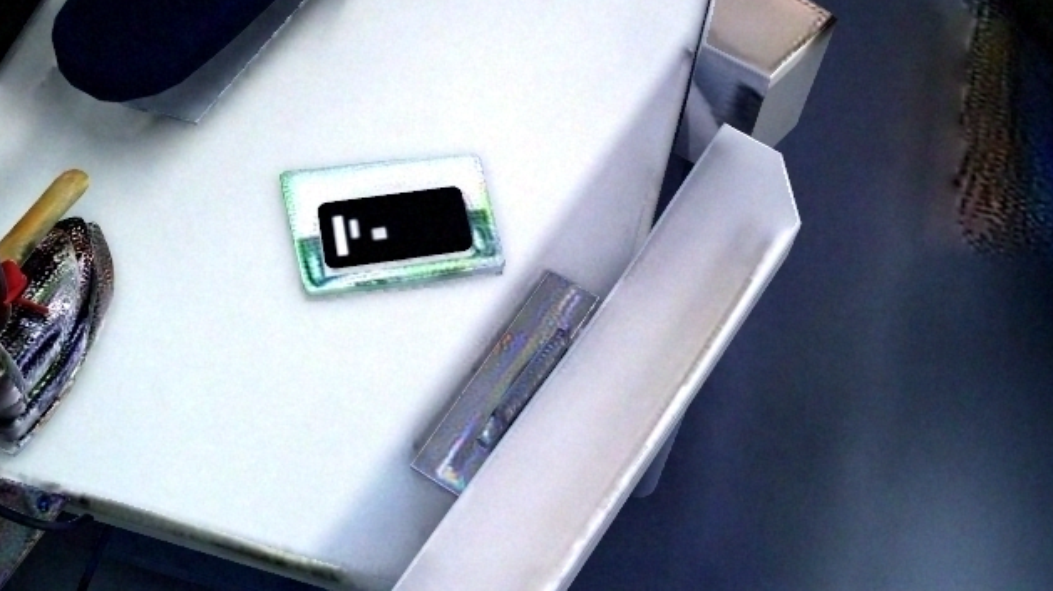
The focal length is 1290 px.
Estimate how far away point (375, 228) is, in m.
1.344
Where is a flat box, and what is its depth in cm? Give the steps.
Pixel: (426, 169)
Edge pixels: (291, 234), (493, 212)
Size in pixels = sqrt((493 - 291)^2 + (234 - 212)^2) = 203 px
True size ≈ 21.4 cm
Distance from the camera = focal length * true size / size in pixels = 1290 * 21.4 / 203 = 136.0 cm
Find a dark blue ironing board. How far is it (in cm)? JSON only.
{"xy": [238, 2], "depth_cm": 134.2}
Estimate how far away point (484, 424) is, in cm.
123.0
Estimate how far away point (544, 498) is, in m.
1.142
